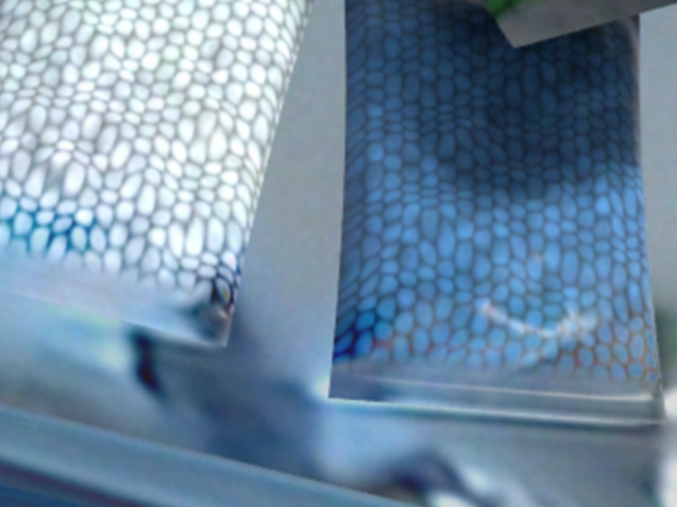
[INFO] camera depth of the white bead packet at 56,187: 22.7 cm
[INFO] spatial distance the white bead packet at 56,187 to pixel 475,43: 6.3 cm
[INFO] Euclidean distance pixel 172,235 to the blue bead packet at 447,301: 3.7 cm
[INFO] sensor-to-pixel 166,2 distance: 24.1 cm
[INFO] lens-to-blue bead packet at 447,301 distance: 22.8 cm
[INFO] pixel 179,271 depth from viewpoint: 22.8 cm
